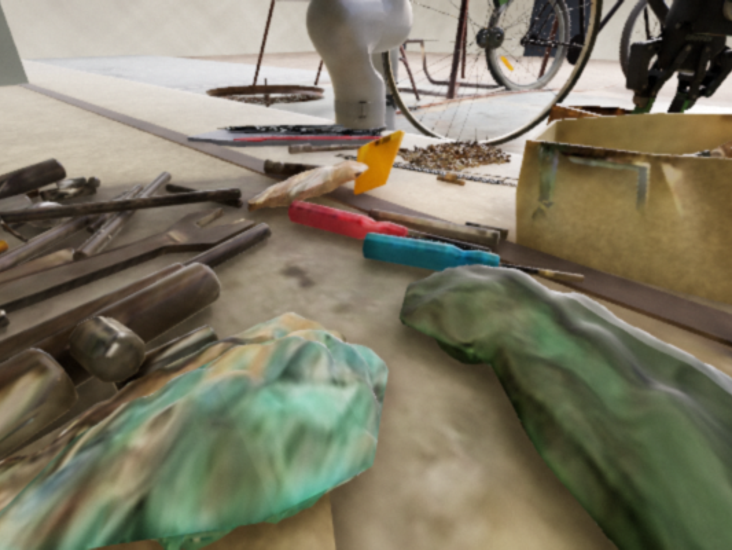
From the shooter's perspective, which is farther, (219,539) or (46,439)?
(46,439)

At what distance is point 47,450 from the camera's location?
168mm

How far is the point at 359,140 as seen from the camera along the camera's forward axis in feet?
2.436

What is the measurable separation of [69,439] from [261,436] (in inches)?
3.63

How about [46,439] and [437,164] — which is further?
[437,164]

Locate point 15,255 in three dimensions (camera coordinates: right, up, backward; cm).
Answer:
(-29.4, 1.7, -31.9)

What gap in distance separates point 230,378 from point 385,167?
365 mm

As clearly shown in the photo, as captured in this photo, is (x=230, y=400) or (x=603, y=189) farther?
(x=603, y=189)

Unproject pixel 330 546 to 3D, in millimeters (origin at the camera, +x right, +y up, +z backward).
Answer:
(-14, -100, -148)

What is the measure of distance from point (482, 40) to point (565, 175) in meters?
1.005

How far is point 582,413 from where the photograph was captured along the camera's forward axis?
0.193 m

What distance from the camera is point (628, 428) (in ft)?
0.614

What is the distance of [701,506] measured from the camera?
0.159m

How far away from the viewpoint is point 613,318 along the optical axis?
0.263m

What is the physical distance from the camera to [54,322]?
0.232 m

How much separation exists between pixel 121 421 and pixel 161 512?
1.88 inches

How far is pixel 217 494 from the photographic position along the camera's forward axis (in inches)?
5.58

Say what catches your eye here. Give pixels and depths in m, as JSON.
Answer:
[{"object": "teal rag", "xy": [236, 462], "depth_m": 0.148}]
